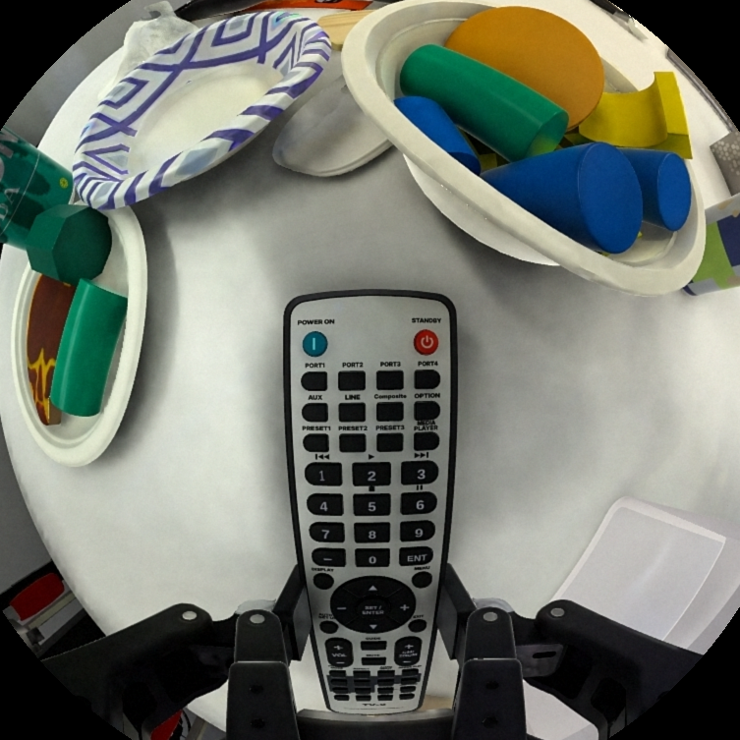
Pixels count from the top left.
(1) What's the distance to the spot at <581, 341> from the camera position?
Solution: About 11.6 centimeters
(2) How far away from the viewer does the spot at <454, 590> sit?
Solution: About 7.7 centimeters
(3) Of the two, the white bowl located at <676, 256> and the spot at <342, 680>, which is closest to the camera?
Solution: The white bowl located at <676, 256>
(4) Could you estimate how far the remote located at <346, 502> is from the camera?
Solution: About 8.3 centimeters
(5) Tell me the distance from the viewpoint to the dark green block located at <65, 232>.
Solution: About 7.7 centimeters
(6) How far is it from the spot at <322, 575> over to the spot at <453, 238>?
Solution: About 13.6 centimeters
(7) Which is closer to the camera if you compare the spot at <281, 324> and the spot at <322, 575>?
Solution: The spot at <322, 575>
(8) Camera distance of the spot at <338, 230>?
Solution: About 11.5 centimeters
